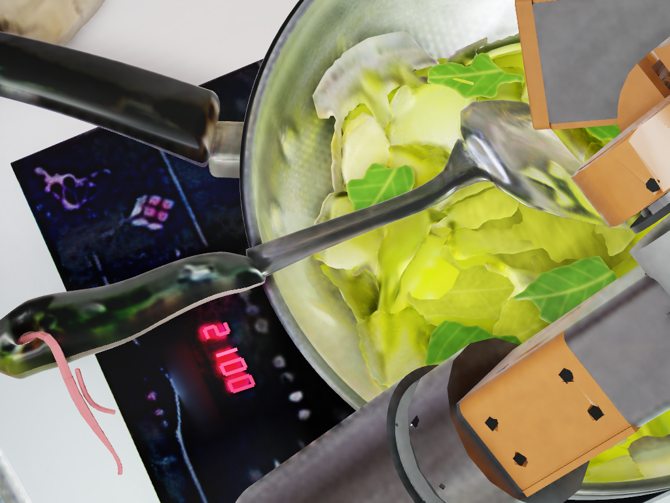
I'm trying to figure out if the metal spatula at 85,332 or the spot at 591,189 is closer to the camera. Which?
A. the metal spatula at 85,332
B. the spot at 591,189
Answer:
B.
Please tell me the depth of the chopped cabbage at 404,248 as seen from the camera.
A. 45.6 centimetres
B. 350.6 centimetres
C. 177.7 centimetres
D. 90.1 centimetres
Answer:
D.
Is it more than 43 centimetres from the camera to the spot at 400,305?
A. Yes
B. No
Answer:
A.
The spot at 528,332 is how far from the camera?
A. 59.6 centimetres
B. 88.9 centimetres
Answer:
B.
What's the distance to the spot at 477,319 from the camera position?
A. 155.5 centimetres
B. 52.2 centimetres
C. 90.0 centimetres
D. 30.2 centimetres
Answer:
C.
